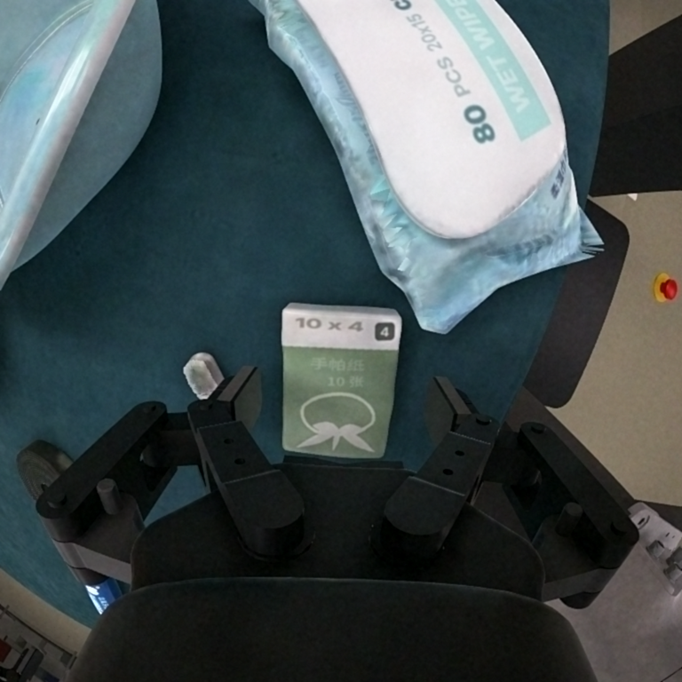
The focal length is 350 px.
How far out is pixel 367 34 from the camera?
8.5 cm

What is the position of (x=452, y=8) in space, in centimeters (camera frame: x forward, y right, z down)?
(7.9, 4.0, -11.8)

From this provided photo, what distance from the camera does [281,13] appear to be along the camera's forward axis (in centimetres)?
8.8

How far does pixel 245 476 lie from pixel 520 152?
0.125 metres

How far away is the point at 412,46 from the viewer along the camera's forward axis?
85 mm

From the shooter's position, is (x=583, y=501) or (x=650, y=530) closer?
(x=583, y=501)

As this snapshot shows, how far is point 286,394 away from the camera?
0.164 metres

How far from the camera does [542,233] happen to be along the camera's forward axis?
120 millimetres

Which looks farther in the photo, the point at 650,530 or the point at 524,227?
the point at 650,530

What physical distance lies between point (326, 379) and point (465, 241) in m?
0.086

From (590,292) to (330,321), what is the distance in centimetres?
90.1

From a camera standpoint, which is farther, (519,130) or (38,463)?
(38,463)

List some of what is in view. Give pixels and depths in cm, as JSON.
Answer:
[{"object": "wet wipes pack", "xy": [447, 82], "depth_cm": 8.9}]

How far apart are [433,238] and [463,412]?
2.43 inches

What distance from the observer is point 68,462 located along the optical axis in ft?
0.670

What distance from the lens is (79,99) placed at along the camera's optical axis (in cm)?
6.2

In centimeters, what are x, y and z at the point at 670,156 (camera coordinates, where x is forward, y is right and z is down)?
(22.3, 36.8, -20.5)

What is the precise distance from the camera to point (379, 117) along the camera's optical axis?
0.311 feet
